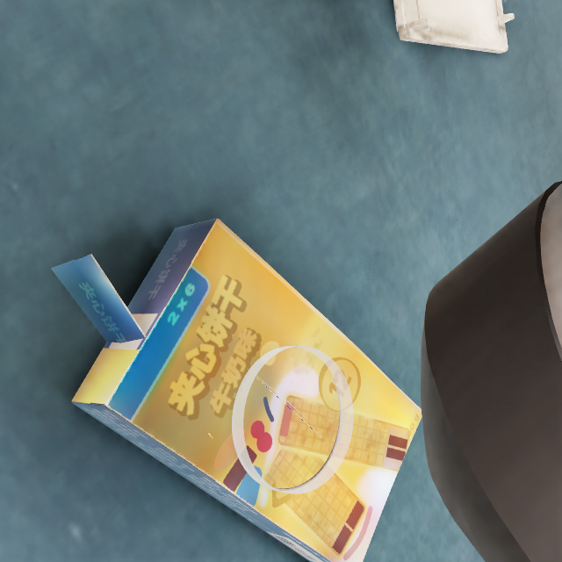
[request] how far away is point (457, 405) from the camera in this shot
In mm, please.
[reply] 130
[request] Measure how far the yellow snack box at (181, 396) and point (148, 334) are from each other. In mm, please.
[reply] 27
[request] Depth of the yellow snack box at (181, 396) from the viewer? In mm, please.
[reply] 285
